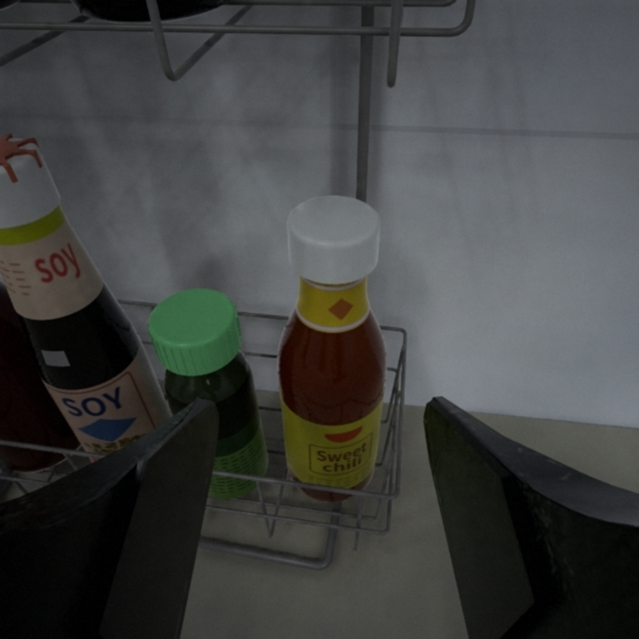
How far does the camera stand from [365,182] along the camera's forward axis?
0.21 m

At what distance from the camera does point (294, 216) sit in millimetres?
168

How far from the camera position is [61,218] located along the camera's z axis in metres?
0.18

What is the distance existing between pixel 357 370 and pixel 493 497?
0.11 meters

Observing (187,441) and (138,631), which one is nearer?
(138,631)

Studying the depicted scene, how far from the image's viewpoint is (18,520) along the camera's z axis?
0.214ft

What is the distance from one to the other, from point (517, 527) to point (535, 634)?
0.061 ft

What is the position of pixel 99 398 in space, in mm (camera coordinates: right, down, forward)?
(-101, 36, 219)

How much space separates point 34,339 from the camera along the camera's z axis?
0.20m

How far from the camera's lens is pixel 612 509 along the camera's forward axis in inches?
2.57

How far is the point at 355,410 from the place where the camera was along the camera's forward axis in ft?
0.68

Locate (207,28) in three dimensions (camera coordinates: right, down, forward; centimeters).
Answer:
(-2.6, -6.7, 11.0)

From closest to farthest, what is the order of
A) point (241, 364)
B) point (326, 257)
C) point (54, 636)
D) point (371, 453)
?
1. point (54, 636)
2. point (326, 257)
3. point (241, 364)
4. point (371, 453)

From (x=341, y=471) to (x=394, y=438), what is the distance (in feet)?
0.12

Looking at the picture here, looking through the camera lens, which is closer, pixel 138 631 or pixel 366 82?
pixel 138 631

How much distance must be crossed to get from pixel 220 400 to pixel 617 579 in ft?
0.56

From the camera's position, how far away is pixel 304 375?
0.644 ft

